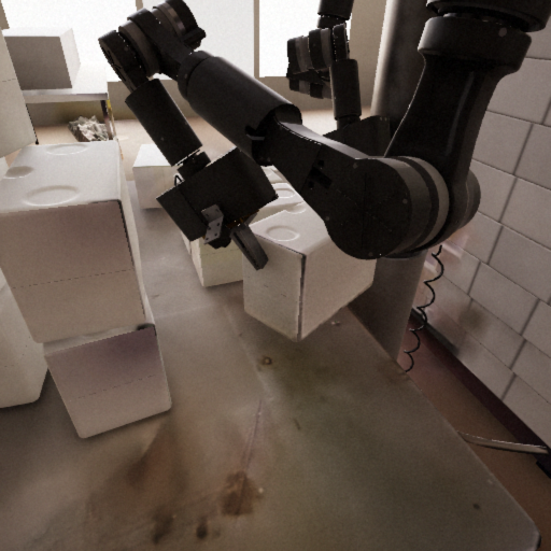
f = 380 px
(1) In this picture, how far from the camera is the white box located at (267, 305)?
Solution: Maybe 0.586 metres.
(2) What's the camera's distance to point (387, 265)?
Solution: About 0.801 metres from the camera.
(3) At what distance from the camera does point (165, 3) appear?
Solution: Roughly 0.422 metres from the viewpoint.
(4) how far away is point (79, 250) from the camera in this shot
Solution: It's roughly 0.373 metres from the lens.
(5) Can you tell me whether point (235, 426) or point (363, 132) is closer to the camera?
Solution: It's point (235, 426).
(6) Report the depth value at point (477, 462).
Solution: It's 0.478 metres away.
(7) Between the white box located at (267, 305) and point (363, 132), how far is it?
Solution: About 0.320 metres, straight-line.
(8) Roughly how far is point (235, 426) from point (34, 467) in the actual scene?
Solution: Best guess: 0.242 metres.
